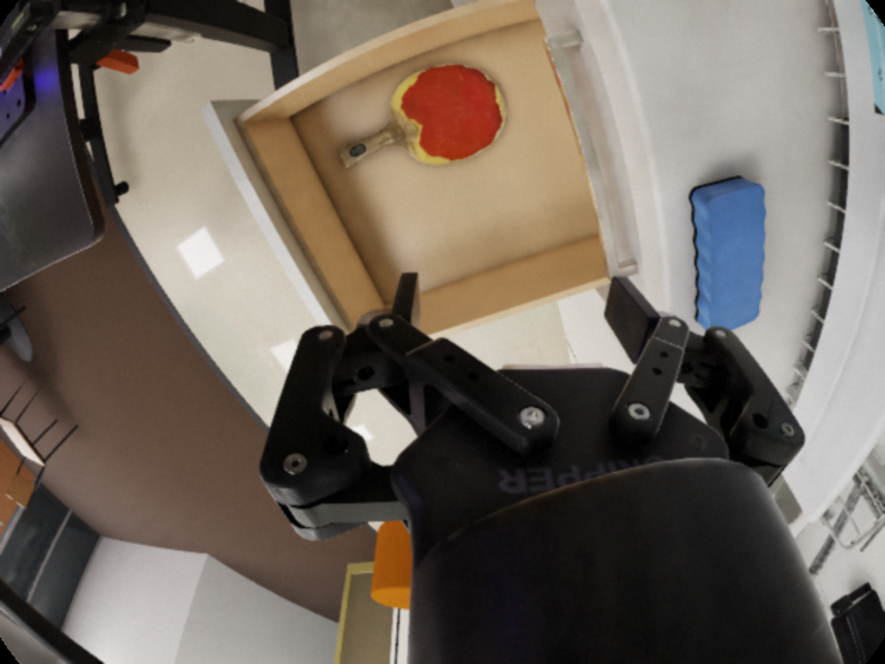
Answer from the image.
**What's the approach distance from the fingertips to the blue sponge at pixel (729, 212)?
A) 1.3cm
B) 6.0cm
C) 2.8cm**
C

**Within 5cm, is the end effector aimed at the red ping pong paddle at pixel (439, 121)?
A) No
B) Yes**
A

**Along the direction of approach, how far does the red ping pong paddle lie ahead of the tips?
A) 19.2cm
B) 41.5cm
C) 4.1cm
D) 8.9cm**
B

